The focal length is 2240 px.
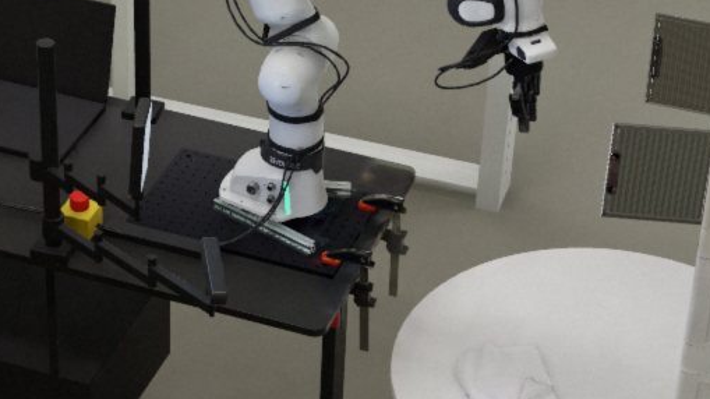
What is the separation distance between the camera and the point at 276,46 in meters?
4.41

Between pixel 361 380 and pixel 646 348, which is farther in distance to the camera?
pixel 361 380

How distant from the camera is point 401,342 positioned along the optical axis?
475.3 centimetres

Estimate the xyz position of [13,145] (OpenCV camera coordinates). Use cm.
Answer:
(-73.3, -11.5, 480.9)

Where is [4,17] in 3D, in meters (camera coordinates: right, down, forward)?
(-0.777, -0.404, 4.971)

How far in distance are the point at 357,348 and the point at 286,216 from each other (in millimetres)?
1391

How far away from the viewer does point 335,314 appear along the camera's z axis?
14.525ft

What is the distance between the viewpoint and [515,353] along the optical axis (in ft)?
15.48

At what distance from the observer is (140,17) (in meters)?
4.80

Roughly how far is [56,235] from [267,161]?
0.45m

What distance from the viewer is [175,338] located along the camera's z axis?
589.8cm

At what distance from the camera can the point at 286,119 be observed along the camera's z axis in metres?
4.45

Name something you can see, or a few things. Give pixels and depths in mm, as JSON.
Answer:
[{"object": "white cloth", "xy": [494, 369], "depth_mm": 4673}]

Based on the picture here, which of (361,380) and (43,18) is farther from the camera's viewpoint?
(361,380)

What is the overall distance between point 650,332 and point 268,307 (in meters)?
0.90

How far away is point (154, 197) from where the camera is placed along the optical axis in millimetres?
4688

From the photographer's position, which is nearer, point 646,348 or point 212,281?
point 212,281

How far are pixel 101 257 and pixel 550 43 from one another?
0.98 m
